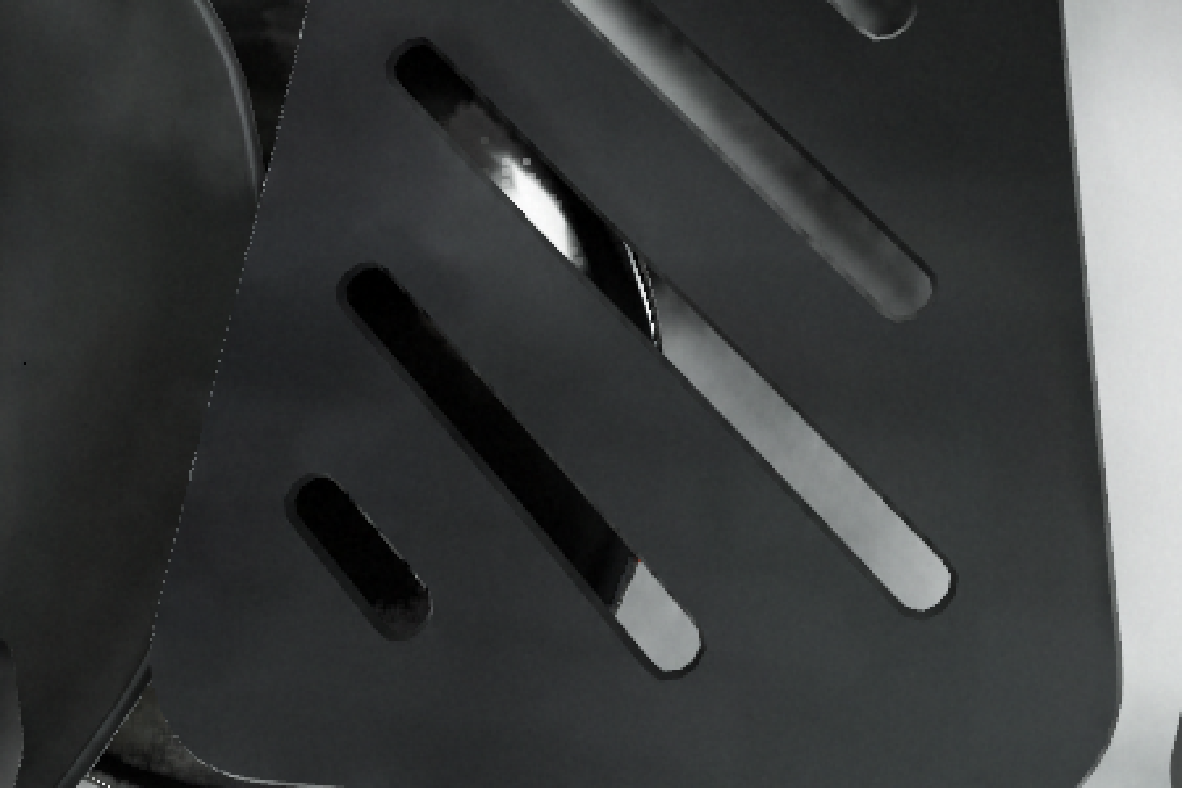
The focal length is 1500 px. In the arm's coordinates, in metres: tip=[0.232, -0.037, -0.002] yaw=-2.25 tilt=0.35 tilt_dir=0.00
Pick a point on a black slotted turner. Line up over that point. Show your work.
Black slotted turner: at (970, 408)
Where the gripper would land: (599, 700)
Offset right in the image ≈ 0.027 m
Offset up in the image ≈ 0.023 m
Image right, in the arm's axes = (cos(yaw), sin(yaw)) = (cos(-2.25), sin(-2.25)) = (-0.628, -0.778)
Image up, in the arm's axes = (-sin(yaw), cos(yaw)) = (0.778, -0.628)
Move = offset right × image right + offset up × image up = 0.027 × (-0.628, -0.778) + 0.023 × (0.778, -0.628) = (0.001, -0.035) m
New position = tip + move = (0.232, -0.037) + (0.001, -0.035) = (0.233, -0.072) m
Length of the move = √(0.001² + (-0.035)²) = 0.035 m
Lined up before moving (within 0.02 m)? 0.035 ≥ 0.02, so no
